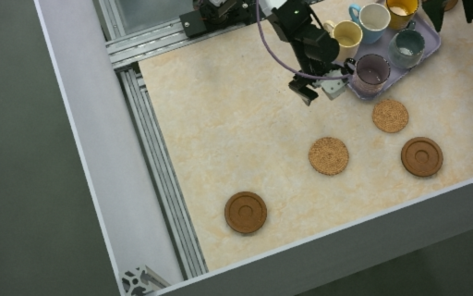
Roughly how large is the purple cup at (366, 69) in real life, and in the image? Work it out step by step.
Real size ≈ 10.9 cm
Opposite edges: (364, 55), (372, 95)
Size in the image = √((372 - 364)² + (95 - 55)²) = 41 px
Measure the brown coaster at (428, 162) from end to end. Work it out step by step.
Real size ≈ 11.2 cm
Opposite edges: (400, 157), (443, 157)
Size in the image = 443 - 400 = 43 px
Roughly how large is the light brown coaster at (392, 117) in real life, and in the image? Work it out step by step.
Real size ≈ 9.5 cm
Opposite edges: (377, 104), (402, 129)
Size in the image = √((402 - 377)² + (129 - 104)²) = 35 px
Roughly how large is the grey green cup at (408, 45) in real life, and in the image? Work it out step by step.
Real size ≈ 10.6 cm
Opposite edges: (393, 63), (420, 34)
Size in the image = √((420 - 393)² + (63 - 34)²) = 40 px
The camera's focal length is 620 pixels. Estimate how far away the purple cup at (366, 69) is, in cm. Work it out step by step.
Depth = focal length · real size / size in the image = 620 · 10.9 / 41 = 164.8 cm
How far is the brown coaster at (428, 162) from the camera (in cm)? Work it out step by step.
Depth = focal length · real size / size in the image = 620 · 11.2 / 43 = 161.5 cm
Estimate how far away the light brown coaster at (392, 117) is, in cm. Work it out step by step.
Depth = focal length · real size / size in the image = 620 · 9.5 / 35 = 168.3 cm
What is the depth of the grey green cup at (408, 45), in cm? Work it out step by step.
Depth = focal length · real size / size in the image = 620 · 10.6 / 40 = 164.3 cm
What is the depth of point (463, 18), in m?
1.80
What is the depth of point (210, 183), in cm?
165.6
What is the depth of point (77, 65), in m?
0.95
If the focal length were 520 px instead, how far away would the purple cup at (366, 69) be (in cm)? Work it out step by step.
Depth = focal length · real size / size in the image = 520 · 10.9 / 41 = 138.2 cm
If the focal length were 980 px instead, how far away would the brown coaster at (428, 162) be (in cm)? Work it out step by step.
Depth = focal length · real size / size in the image = 980 · 11.2 / 43 = 255.3 cm
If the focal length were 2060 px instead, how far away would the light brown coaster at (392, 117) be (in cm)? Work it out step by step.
Depth = focal length · real size / size in the image = 2060 · 9.5 / 35 = 559.1 cm
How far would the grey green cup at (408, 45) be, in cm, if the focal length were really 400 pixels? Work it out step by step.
Depth = focal length · real size / size in the image = 400 · 10.6 / 40 = 106.0 cm
